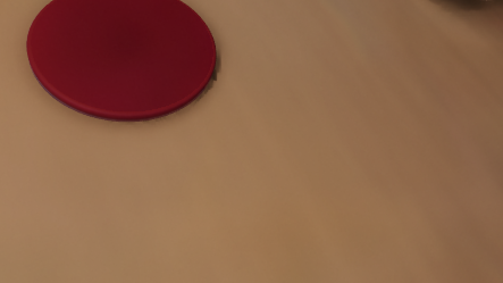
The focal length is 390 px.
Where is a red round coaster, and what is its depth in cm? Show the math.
Location: (100, 31)
Edge pixels: (27, 52), (216, 52)
Apparent size = 216 - 27 = 189 px
True size: about 8.8 cm
Distance from the camera = focal length * true size / apparent size = 390 * 8.8 / 189 = 18.2 cm
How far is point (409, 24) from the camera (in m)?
0.291
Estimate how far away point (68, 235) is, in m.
0.140
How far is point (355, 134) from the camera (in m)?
0.209
